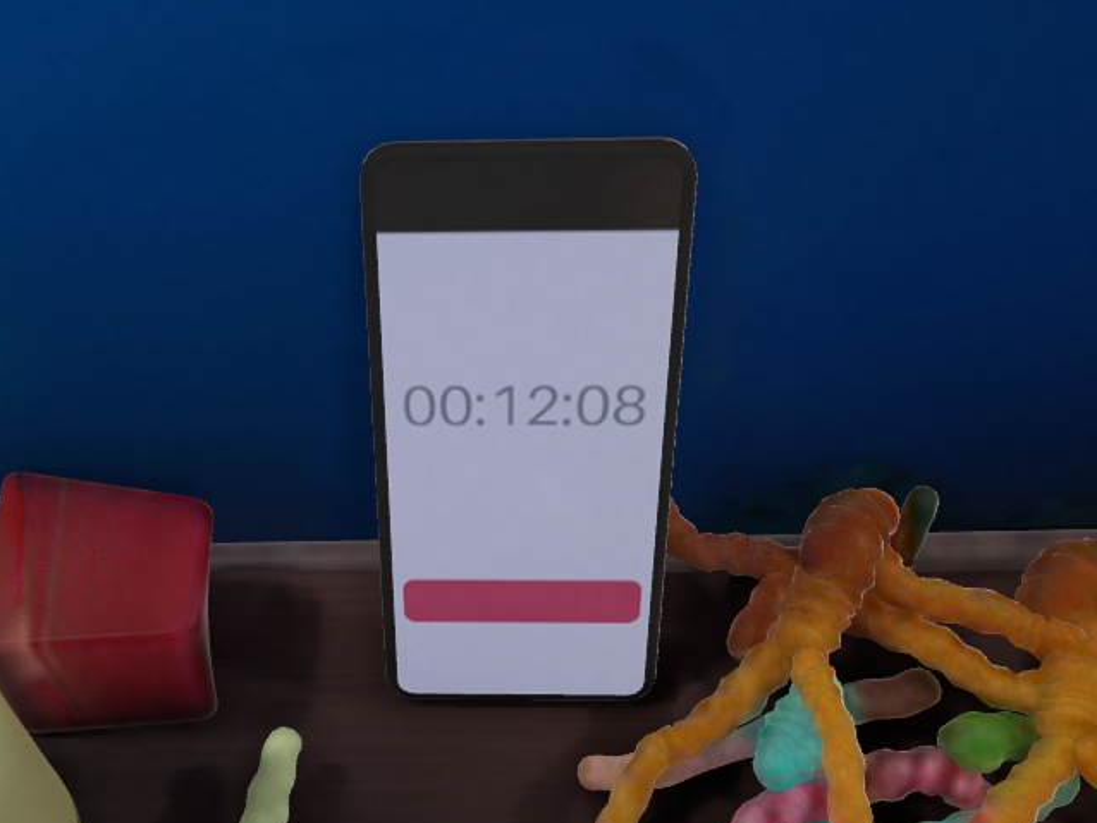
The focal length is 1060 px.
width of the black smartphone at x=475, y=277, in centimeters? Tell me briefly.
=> Close to 7.4 centimeters.
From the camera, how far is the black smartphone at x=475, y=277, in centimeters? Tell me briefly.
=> Looks like 24.1 centimeters.
